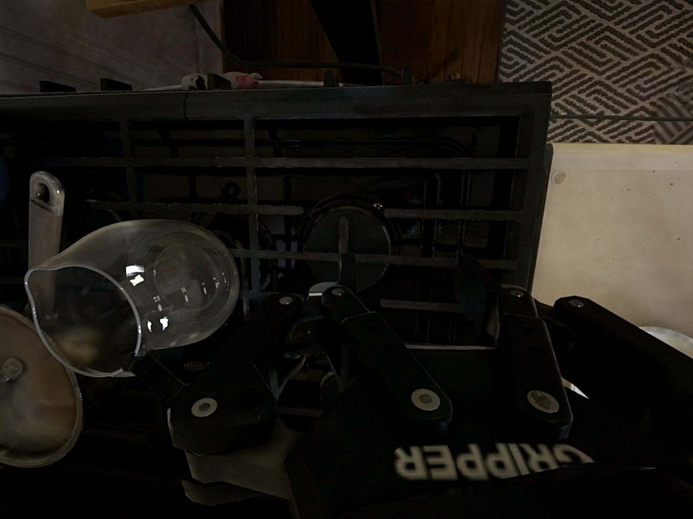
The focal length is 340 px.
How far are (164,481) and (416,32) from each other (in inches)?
53.91

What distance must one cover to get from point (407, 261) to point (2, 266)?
0.582m

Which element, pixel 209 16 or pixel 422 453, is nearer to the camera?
pixel 422 453

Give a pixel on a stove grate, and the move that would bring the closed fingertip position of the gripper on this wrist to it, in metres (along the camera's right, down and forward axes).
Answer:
[85, 110], offset (-0.325, -0.174, 0.210)

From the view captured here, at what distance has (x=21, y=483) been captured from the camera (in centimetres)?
52.6

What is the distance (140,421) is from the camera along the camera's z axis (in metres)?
0.471

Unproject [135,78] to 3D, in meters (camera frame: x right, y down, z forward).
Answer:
(-0.546, -0.469, 0.869)

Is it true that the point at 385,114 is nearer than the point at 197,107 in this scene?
Yes

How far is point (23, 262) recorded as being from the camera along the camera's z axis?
0.493m

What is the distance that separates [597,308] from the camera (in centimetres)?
11.5

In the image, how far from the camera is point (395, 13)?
1.139 metres

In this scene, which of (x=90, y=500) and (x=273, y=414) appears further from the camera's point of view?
(x=90, y=500)

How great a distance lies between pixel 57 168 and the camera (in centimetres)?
46.6

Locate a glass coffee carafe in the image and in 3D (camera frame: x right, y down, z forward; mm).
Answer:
(182, 279), at (-144, 17, 296)

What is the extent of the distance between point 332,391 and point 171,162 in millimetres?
344

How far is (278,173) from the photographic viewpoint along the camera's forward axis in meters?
0.425

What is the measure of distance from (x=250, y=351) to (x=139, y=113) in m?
0.393

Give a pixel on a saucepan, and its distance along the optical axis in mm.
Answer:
(38,238), 302 mm

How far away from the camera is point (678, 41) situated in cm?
103.7

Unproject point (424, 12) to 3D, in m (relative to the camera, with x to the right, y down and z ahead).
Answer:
(0.260, -0.828, 1.126)
